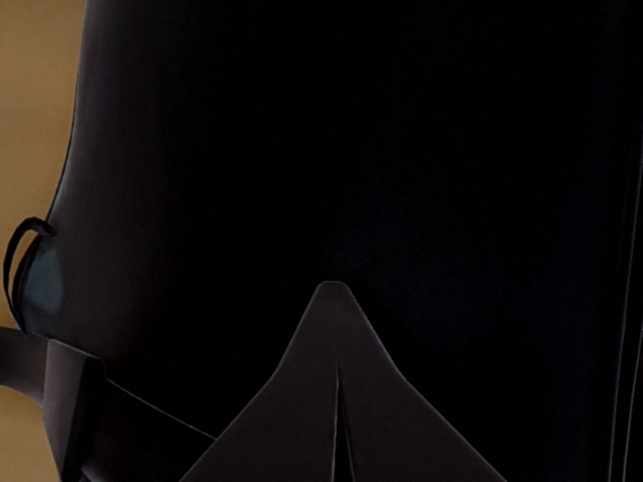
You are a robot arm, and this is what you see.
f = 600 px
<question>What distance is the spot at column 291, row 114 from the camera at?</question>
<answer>0.124 m</answer>
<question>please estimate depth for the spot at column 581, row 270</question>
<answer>0.090 m</answer>
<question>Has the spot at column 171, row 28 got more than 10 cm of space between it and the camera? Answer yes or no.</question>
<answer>Yes</answer>
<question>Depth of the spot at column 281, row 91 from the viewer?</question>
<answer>0.127 m</answer>
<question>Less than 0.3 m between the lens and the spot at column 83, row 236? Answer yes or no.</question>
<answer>Yes</answer>
